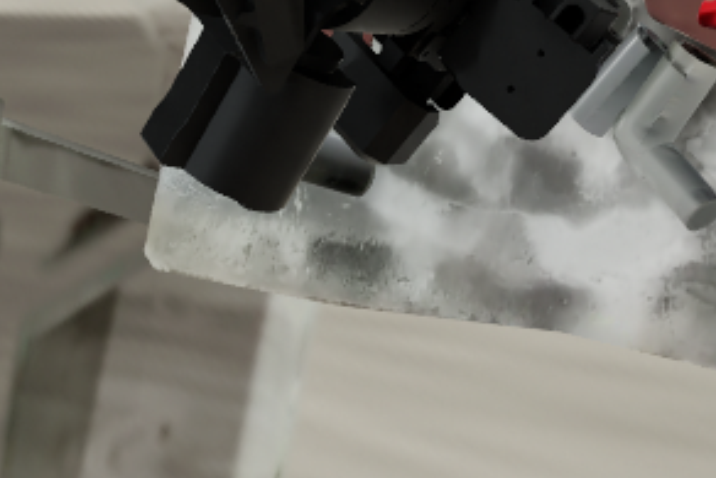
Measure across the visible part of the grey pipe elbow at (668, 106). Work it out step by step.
True span ≈ 7.6 cm
Edges: (667, 49), (670, 207)
Apparent span = √((670 − 667)² + (207 − 49)²) = 158 px
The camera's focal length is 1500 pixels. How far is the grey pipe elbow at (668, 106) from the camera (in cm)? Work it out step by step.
Distance from the camera = focal length × true span ÷ apparent span = 1500 × 7.6 ÷ 158 = 72.2 cm
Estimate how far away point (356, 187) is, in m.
0.866
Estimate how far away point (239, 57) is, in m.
0.550
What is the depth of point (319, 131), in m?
0.583
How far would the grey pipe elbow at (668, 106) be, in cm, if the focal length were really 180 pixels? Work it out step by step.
Distance from the camera = focal length × true span ÷ apparent span = 180 × 7.6 ÷ 158 = 8.7 cm
